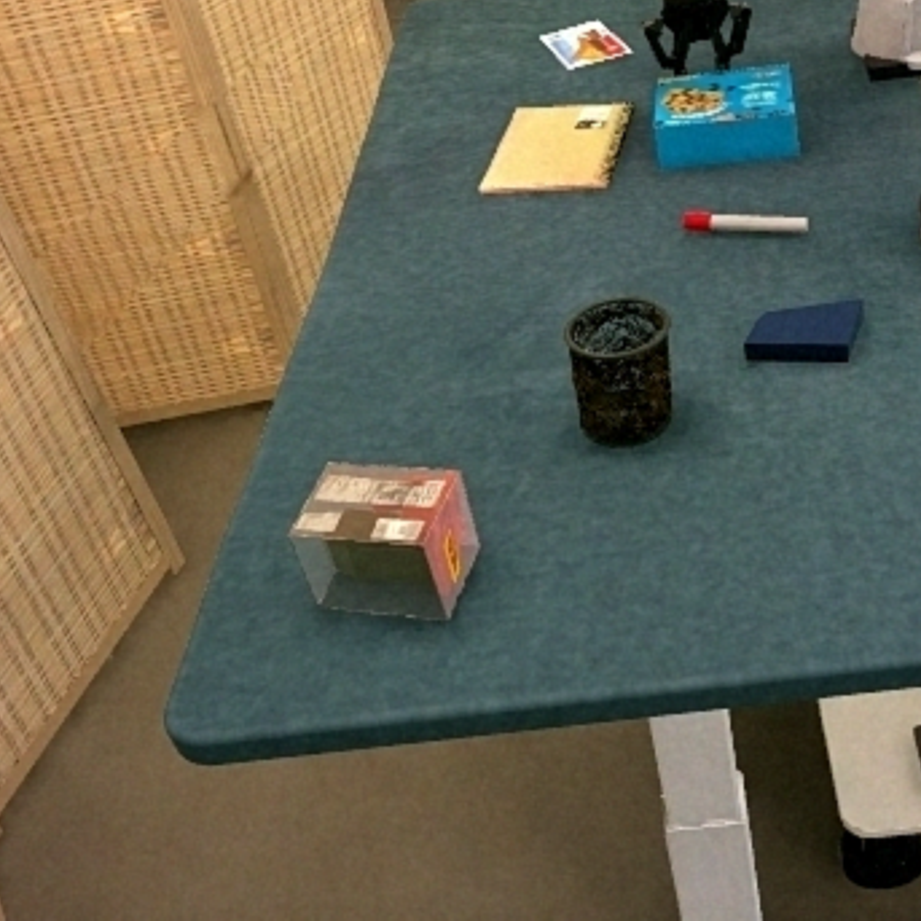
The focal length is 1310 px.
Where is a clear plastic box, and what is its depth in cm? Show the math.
Pixel: (401, 565)
Edges: (290, 532), (480, 548)
Size in pixels = √((480 − 290)² + (548 − 532)²) = 191 px
Actual size ≈ 14.9 cm
Distance from the camera = focal length × actual size ÷ size in pixels = 1310 × 14.9 ÷ 191 = 102.2 cm
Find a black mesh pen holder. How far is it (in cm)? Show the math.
Pixel: (608, 428)
Edges: (616, 296), (620, 448)
Size in pixels = √((620 − 616)² + (448 − 296)²) = 152 px
Actual size ≈ 13.1 cm
Distance from the camera = focal length × actual size ÷ size in pixels = 1310 × 13.1 ÷ 152 = 112.9 cm
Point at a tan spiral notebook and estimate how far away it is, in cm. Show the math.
Pixel: (589, 159)
Edges: (496, 151), (622, 145)
Size in pixels = √((622 − 496)² + (151 − 145)²) = 126 px
Actual size ≈ 15.8 cm
Distance from the camera = focal length × actual size ÷ size in pixels = 1310 × 15.8 ÷ 126 = 164.3 cm
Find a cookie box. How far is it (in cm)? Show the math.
Pixel: (707, 100)
Edges: (655, 125), (794, 109)
Size in pixels = √((794 − 655)² + (125 − 109)²) = 140 px
Actual size ≈ 15.8 cm
Distance from the camera = focal length × actual size ÷ size in pixels = 1310 × 15.8 ÷ 140 = 147.8 cm
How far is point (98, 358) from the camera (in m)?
2.435
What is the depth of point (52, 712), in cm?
189.4
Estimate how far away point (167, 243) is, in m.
2.329
